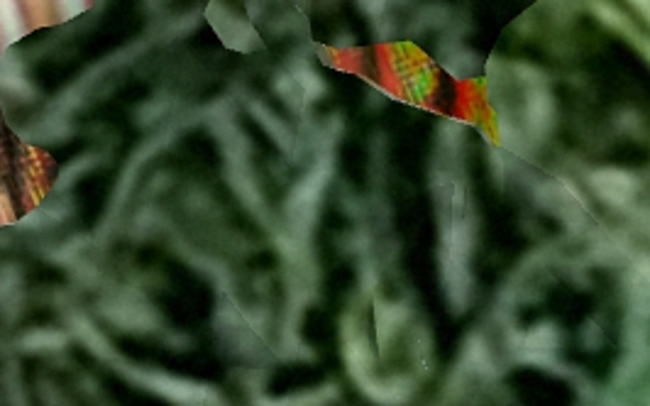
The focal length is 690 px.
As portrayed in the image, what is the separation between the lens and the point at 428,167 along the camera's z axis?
0.375 feet

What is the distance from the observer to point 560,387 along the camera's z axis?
0.390 ft

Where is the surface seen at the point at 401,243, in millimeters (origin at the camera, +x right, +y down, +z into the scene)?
(11, 6, 114)

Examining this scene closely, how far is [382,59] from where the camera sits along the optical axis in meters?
0.122

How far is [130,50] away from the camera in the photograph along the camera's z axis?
107 millimetres

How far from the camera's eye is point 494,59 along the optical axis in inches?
4.43

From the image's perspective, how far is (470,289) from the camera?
114 mm

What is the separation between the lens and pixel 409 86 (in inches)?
4.86

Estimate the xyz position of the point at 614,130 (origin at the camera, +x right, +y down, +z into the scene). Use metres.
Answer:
(0.042, -0.011, 0.117)

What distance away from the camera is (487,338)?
11.4 cm

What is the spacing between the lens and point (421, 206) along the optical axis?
0.115m

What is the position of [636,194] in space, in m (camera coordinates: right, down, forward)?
(0.045, -0.002, 0.117)
